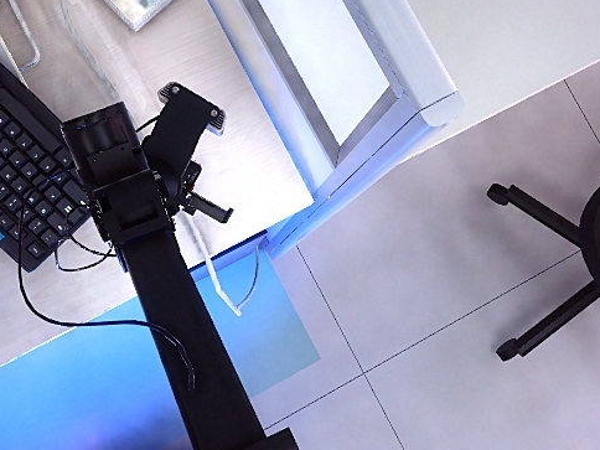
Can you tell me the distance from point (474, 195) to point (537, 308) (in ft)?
1.008

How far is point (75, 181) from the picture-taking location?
886 millimetres

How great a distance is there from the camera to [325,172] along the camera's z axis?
91.5cm

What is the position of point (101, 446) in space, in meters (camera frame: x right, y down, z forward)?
(-0.428, 0.477, 1.637)

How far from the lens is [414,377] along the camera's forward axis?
5.736 feet

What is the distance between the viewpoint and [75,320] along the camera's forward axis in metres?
0.942

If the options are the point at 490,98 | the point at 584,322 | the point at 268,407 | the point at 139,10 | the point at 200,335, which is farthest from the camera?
the point at 584,322

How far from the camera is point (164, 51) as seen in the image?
1002 millimetres

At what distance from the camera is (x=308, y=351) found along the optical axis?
172.3 cm

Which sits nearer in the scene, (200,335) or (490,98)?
(200,335)

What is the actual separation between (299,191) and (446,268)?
877mm

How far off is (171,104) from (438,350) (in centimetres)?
117.2

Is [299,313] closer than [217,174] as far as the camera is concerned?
No

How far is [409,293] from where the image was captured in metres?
1.773

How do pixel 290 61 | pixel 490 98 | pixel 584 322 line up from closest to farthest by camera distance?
pixel 290 61 → pixel 490 98 → pixel 584 322

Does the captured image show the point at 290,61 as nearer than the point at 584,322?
Yes

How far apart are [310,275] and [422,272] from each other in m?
0.266

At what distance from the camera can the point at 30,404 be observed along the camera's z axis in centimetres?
162.9

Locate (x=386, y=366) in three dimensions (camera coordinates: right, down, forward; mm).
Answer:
(198, 324, 1743)

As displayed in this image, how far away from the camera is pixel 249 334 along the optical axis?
5.613 feet

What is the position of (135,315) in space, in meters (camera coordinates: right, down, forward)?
(-0.364, 0.200, 1.683)

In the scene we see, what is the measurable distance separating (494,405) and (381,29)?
138.0 centimetres

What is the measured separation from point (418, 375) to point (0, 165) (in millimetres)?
1150
